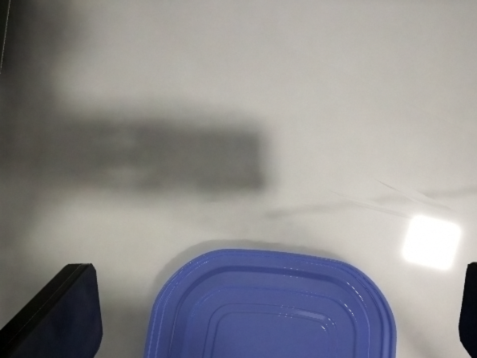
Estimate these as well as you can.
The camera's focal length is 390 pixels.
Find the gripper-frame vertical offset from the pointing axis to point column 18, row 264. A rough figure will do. down by 4cm
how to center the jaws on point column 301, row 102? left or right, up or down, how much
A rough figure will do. right by 1cm and up by 4cm
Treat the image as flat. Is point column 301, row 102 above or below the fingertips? above
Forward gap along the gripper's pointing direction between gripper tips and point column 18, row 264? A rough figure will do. 7cm
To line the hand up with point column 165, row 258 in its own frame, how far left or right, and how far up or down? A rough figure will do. left by 5cm and down by 3cm
